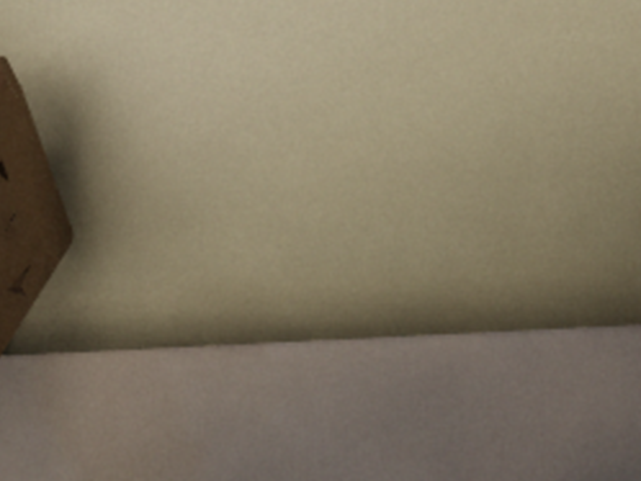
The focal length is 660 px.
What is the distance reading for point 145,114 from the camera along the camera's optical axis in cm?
7.6

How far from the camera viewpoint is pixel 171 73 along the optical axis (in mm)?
74

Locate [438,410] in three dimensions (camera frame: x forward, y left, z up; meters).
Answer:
(0.073, -0.013, -0.018)

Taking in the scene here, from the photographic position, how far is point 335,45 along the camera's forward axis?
0.07m

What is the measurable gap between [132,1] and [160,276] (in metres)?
0.03

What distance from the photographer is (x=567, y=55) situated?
6.9 centimetres

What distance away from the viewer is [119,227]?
79mm

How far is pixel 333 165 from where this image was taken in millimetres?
75

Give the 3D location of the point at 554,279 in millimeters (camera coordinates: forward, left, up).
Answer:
(75, -28, -4)

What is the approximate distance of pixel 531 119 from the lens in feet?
0.23

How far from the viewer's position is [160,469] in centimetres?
7.8

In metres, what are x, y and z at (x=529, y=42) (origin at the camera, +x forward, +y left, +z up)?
(0.069, -0.023, 0.022)

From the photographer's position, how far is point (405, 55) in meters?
0.07
